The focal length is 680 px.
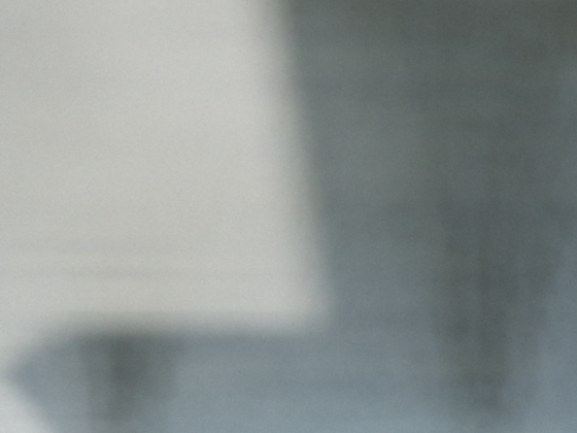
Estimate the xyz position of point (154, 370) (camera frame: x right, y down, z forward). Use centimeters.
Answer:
(-1.4, 1.6, 7.0)

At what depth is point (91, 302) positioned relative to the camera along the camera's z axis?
62 millimetres

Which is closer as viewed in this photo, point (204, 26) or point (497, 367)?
point (204, 26)

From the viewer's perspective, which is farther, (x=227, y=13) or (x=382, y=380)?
(x=382, y=380)

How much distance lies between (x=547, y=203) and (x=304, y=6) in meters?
0.025

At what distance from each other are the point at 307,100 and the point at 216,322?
1.04 inches

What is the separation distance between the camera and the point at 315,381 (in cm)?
7.1

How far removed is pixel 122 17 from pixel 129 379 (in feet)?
0.138

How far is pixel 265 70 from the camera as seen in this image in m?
0.044

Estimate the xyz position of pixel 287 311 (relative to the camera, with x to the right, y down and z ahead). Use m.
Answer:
(0.000, 0.009, 0.062)

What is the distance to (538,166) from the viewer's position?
4.9cm

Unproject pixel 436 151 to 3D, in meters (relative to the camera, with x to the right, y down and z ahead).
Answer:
(0.010, -0.005, 0.048)

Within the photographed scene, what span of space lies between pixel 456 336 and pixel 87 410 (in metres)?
0.041

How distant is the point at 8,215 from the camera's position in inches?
2.12

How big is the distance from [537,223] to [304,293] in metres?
0.020

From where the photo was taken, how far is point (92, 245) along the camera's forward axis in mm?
56

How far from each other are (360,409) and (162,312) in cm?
2.6

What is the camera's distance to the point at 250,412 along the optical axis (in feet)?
0.249

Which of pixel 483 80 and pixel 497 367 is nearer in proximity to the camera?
pixel 483 80

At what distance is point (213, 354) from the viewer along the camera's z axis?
0.067 meters

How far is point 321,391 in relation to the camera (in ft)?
0.237
